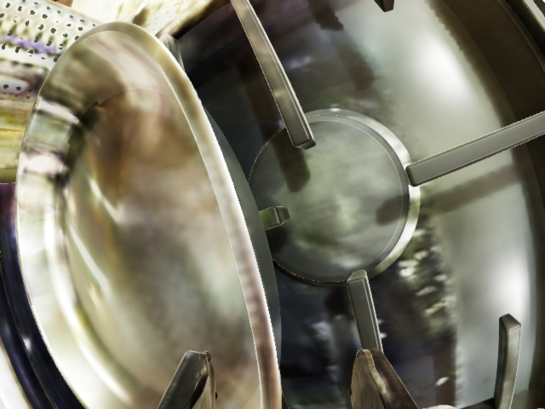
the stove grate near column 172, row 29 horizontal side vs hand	Left.
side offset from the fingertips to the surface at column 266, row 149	0.7 cm left.
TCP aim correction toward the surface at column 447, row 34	10.0 cm right, 14.9 cm up.
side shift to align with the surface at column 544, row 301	15.9 cm right.
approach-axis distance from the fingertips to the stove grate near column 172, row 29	6.8 cm.
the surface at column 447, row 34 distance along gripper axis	4.6 cm.
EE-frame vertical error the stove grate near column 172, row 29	15.6 cm up.
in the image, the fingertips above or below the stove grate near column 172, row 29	Below.
